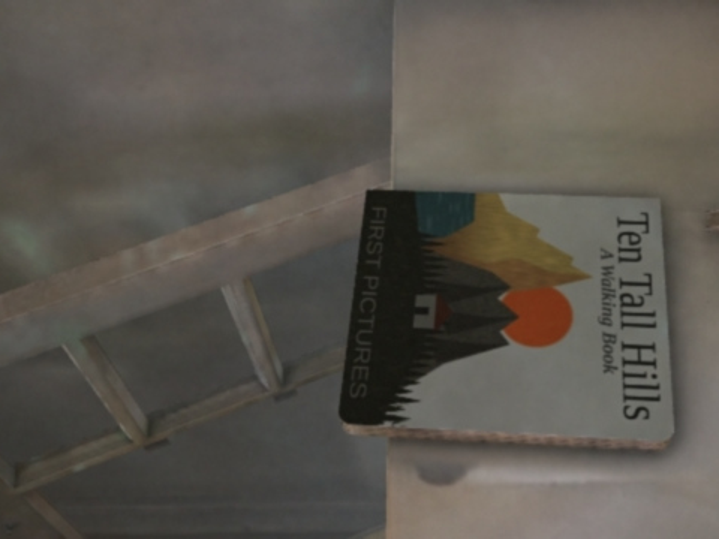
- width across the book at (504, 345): 18 cm
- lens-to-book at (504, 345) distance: 59 cm
